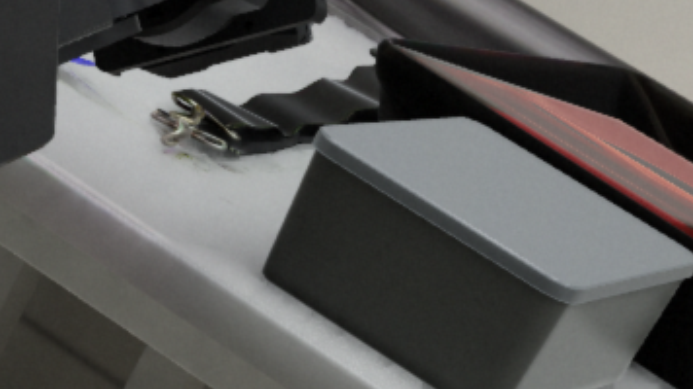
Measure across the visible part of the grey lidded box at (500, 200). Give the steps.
Physical size ≈ 14.7 cm
Opposite edges: (372, 122), (642, 287)
Apparent size = √((642 − 372)² + (287 − 122)²) = 316 px
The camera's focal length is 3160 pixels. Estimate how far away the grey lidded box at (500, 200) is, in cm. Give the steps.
Depth = focal length × physical size ÷ apparent size = 3160 × 14.7 ÷ 316 = 147.0 cm
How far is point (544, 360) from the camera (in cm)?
140.4
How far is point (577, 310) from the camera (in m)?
1.399
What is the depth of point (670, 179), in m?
1.746
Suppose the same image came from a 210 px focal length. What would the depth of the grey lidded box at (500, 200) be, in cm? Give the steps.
Depth = focal length × physical size ÷ apparent size = 210 × 14.7 ÷ 316 = 9.8 cm
